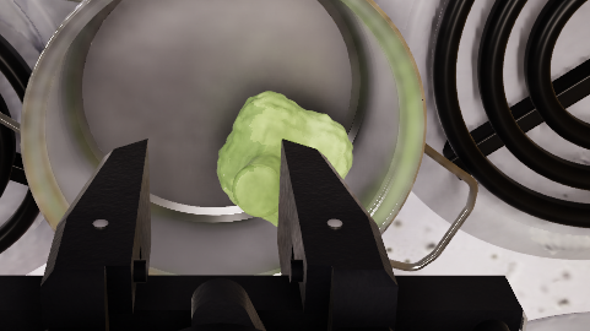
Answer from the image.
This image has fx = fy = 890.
claw tip to the spot at <215, 161> distance ... 0.07 m
